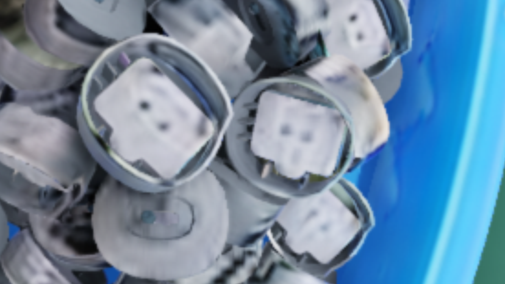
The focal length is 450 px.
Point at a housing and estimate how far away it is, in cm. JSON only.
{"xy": [154, 87], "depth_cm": 8.4}
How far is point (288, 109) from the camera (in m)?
0.10
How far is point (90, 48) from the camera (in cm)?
8.4
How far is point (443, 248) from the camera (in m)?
0.09
